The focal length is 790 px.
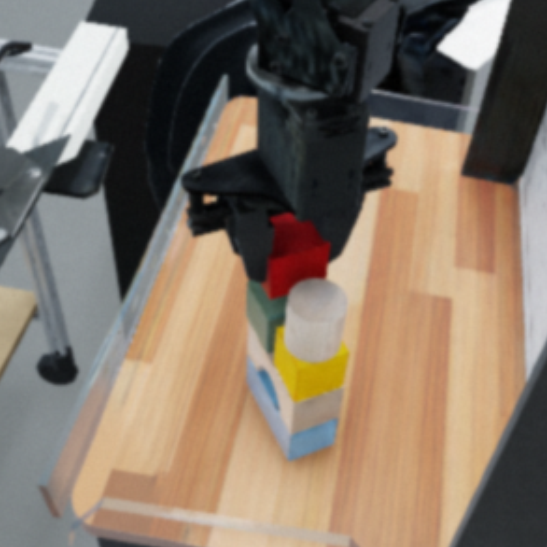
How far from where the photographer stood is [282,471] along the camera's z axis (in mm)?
441

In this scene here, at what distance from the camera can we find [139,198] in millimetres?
977

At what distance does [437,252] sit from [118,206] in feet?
1.72

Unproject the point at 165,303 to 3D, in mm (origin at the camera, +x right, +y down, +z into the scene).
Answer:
(-70, 20, 523)

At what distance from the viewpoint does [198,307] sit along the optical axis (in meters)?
0.52

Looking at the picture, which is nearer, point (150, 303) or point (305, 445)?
point (305, 445)

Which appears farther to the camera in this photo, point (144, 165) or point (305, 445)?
point (144, 165)

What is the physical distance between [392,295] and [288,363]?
0.536 ft

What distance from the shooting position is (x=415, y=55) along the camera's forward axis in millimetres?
816

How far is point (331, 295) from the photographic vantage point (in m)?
0.37

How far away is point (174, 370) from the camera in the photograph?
486 millimetres

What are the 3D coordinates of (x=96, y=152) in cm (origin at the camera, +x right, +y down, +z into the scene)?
(-14.3, -9.8, 66.6)

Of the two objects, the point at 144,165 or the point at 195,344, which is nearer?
the point at 195,344

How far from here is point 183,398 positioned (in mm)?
472

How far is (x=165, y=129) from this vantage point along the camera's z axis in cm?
86.5

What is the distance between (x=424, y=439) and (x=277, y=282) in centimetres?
14.6

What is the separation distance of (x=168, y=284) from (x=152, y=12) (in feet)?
1.46
